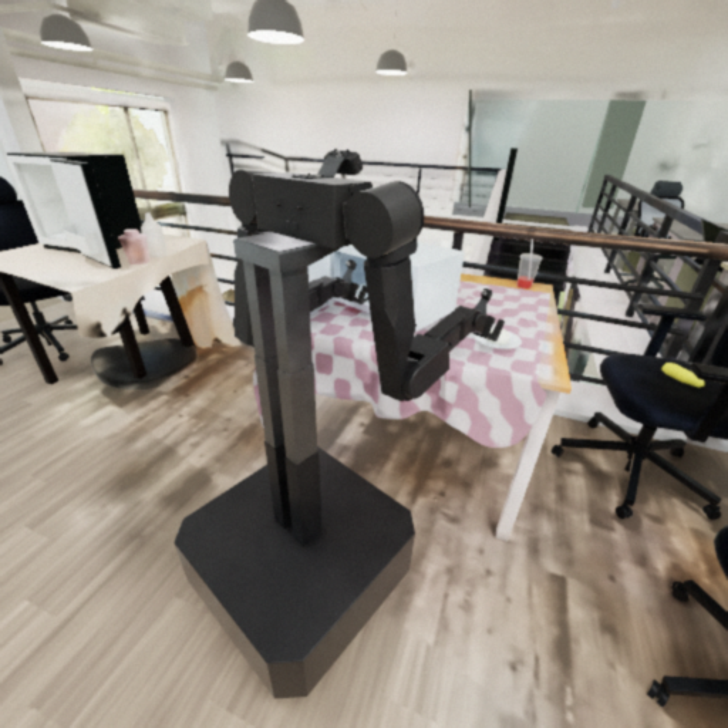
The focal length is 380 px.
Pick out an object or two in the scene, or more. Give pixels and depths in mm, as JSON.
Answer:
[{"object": "pink container", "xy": [138, 241], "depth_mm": 1897}, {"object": "black white box", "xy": [101, 209], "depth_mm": 1717}, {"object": "office chair", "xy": [651, 403], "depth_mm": 1473}]

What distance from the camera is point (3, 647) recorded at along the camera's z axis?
1.159 meters

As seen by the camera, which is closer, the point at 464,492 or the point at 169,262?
the point at 464,492

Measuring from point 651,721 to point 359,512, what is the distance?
975 mm

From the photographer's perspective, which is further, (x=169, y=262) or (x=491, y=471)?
(x=169, y=262)

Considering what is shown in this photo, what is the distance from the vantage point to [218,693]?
1.079 meters

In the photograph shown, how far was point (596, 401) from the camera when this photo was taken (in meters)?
2.301

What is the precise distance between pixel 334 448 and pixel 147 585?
92.7cm

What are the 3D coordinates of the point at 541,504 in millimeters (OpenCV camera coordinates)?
(779, 616, 1682)

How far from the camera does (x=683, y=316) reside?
65.99 inches

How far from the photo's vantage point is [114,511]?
1586 mm

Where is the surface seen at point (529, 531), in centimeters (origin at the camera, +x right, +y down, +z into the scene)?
(67.7, 68.3, 156.2)

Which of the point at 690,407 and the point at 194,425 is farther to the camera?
the point at 194,425

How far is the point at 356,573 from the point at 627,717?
838mm

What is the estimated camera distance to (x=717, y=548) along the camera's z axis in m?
1.073

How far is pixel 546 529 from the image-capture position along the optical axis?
1570mm

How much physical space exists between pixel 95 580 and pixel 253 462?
708 millimetres

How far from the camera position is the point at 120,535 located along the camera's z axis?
1492 millimetres
